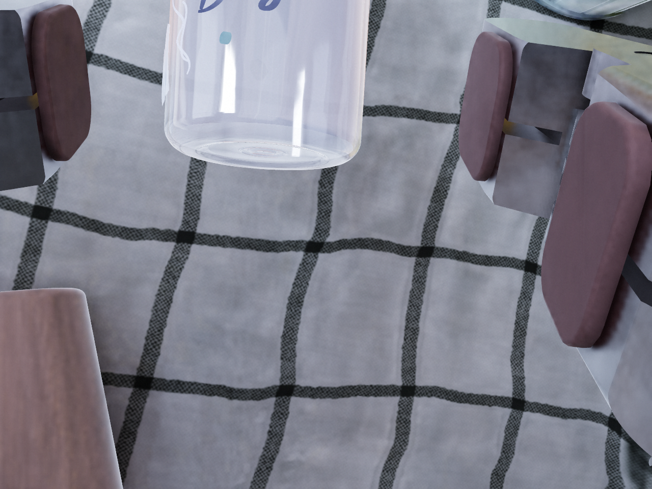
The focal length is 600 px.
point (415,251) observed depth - 26.3 centimetres.
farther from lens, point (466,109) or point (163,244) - Point (163,244).
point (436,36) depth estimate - 26.9 centimetres.
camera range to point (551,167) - 11.7 centimetres.
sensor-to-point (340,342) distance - 25.4 centimetres.
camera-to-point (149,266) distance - 23.8 centimetres.
